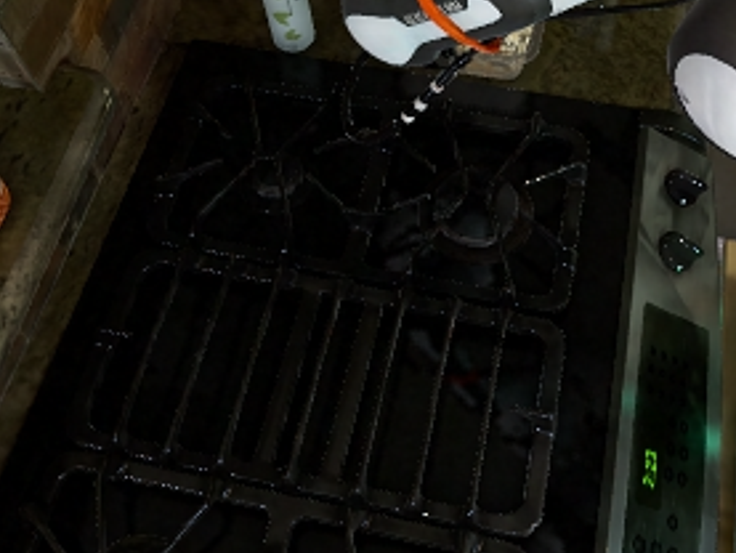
Tell me the distance from the camera to pixel [429, 463]. Give it in metres.
=> approximately 0.951m
From where this photo was taken, how far away is pixel [357, 309]? Give it in metres.
=> approximately 1.023m
From the camera's point of view, which is nearer: pixel [474, 102] or pixel [83, 418]?
=> pixel [83, 418]
Pixel [399, 408] — depth? Give it in metres.
=> approximately 0.976m
Pixel [474, 102] to pixel [429, 463], how far? Give it in metres.
=> approximately 0.422m
From the viewpoint of this shot, is pixel [142, 86] under 1.8m away?
=> yes
depth from camera for pixel [49, 280]
Give it in metres.
=> approximately 1.060m
